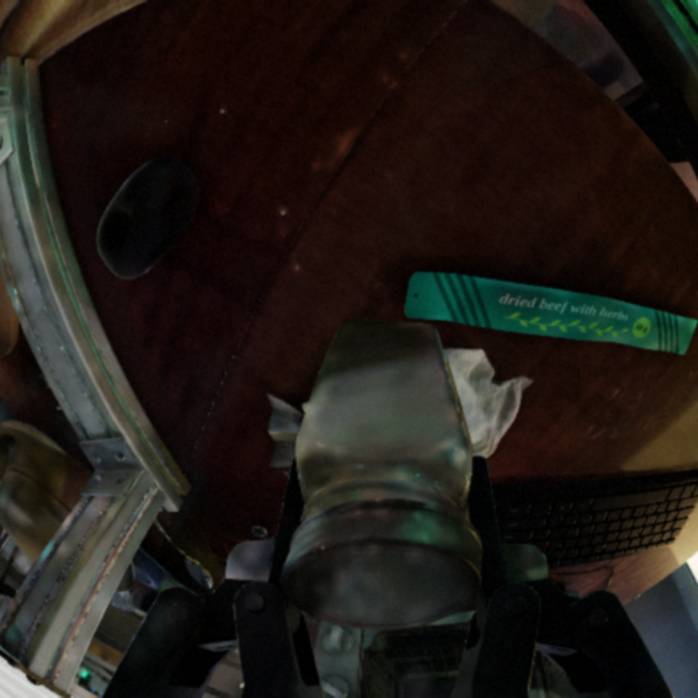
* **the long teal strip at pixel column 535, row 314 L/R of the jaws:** Right
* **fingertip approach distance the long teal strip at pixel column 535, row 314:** 14.5 centimetres
